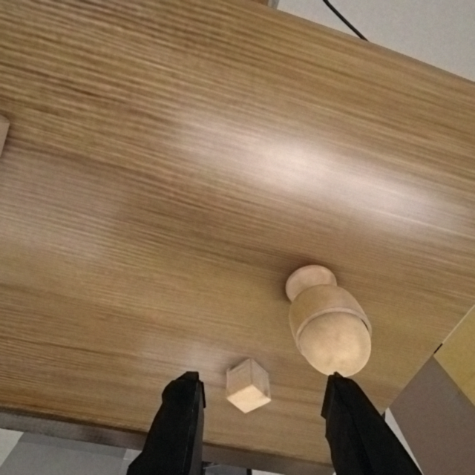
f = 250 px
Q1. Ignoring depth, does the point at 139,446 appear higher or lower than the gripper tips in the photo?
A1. lower

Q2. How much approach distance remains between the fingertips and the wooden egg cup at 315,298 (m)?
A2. 0.06

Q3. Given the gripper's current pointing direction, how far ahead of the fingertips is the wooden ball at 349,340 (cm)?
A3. 3

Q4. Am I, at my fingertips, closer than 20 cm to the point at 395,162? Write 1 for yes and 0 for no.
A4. 1

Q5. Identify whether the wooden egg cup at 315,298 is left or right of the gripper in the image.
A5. right

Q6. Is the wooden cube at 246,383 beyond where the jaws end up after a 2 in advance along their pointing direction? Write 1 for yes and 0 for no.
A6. 1

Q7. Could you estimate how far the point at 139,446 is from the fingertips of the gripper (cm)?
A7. 31

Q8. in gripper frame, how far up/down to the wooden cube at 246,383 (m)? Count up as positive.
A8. -0.11

